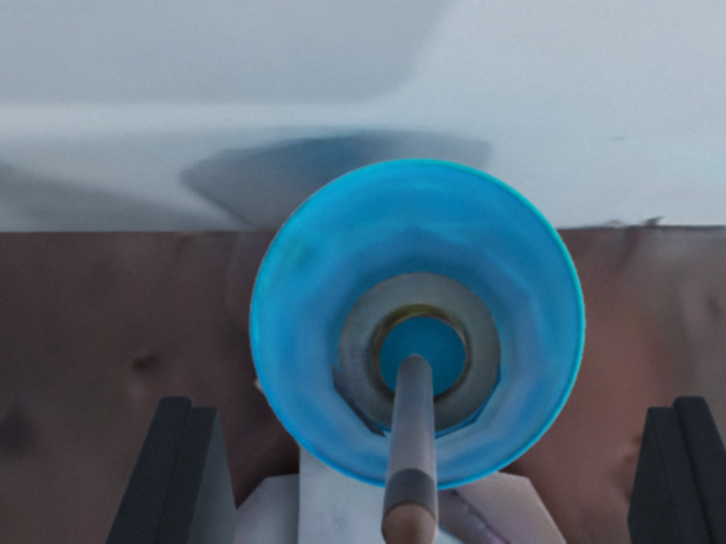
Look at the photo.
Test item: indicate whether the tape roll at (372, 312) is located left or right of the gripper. It's left for the tape roll at (372, 312).
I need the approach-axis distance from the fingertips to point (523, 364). 0.113 metres forward.
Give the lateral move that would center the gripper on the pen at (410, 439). 0.004 metres to the left, more or less.
